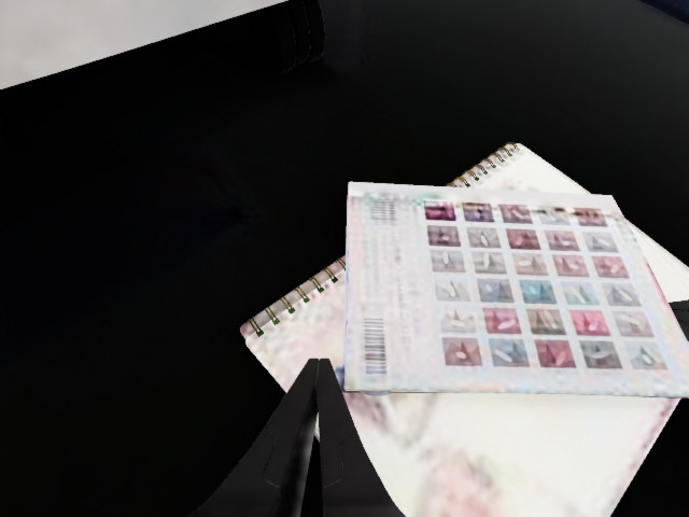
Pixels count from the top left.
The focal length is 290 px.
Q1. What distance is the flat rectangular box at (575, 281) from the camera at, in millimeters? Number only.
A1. 132

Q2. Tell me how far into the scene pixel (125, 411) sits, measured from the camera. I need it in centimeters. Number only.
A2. 12.2

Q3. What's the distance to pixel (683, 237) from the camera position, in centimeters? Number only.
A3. 17.8

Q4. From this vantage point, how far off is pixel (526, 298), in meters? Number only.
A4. 0.127

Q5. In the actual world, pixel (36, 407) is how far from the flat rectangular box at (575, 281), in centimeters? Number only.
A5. 24.4

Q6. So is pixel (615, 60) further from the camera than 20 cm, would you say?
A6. Yep.

